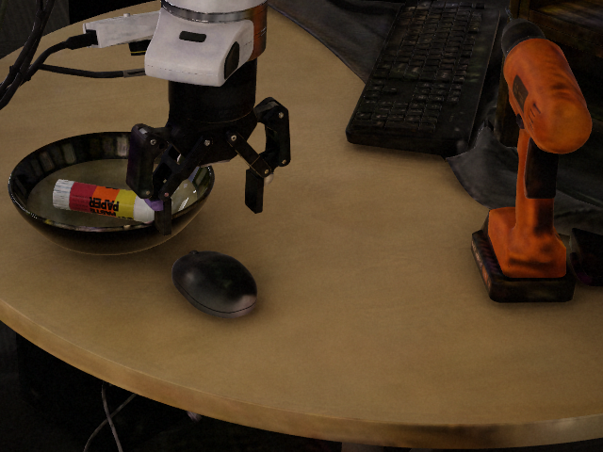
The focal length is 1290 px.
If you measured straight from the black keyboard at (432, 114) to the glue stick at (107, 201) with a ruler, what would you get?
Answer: 0.42 meters
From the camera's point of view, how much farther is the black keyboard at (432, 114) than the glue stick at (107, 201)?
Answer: 0.22 meters
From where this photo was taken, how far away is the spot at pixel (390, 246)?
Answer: 1.28 meters
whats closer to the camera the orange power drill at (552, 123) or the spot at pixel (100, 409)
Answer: the orange power drill at (552, 123)
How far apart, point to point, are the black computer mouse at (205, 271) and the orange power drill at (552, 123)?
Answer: 0.33 meters
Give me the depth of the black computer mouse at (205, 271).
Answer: 1.17 meters
